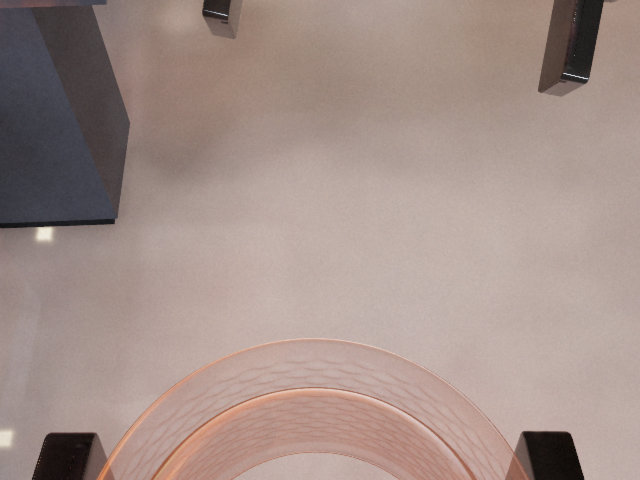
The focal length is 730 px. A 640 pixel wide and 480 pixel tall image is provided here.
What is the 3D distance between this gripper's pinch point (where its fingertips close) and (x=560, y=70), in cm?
12.0

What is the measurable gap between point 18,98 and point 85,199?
0.12 meters

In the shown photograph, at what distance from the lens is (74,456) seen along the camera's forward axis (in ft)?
0.32

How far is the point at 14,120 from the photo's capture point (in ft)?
1.76

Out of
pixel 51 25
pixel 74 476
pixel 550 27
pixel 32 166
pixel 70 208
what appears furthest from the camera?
pixel 70 208

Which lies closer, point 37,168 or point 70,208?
point 37,168

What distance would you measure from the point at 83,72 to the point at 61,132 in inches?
2.00

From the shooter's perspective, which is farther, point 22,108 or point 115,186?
point 115,186

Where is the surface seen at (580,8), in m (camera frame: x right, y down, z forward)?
(0.065, -0.058, 0.182)

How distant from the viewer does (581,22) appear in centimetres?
18.3

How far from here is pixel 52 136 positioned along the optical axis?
0.55 meters

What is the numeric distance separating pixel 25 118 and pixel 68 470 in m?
0.49

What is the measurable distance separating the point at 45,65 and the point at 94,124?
0.09 m

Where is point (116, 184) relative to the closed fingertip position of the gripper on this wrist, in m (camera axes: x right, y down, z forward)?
(-0.178, -0.079, 0.531)

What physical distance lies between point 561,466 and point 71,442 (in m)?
0.07

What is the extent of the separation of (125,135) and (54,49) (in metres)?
0.19

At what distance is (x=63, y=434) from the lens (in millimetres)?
102

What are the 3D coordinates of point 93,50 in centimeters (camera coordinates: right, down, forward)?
(-18.3, -15.3, 59.0)

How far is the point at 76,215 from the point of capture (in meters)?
0.64

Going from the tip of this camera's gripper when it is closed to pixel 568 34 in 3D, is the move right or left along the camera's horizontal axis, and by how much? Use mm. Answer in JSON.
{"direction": "right", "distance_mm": 64}

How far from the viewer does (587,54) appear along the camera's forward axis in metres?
0.18

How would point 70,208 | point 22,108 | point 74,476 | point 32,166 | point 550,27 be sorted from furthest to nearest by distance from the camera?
point 70,208 → point 32,166 → point 22,108 → point 550,27 → point 74,476

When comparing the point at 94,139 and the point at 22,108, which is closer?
the point at 22,108

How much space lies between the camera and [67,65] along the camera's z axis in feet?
1.71

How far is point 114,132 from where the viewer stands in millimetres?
645

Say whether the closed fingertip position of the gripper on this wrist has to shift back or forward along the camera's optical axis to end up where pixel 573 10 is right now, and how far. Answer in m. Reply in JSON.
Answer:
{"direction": "forward", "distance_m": 0.070}

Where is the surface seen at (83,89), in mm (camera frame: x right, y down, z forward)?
(-181, -115, 558)
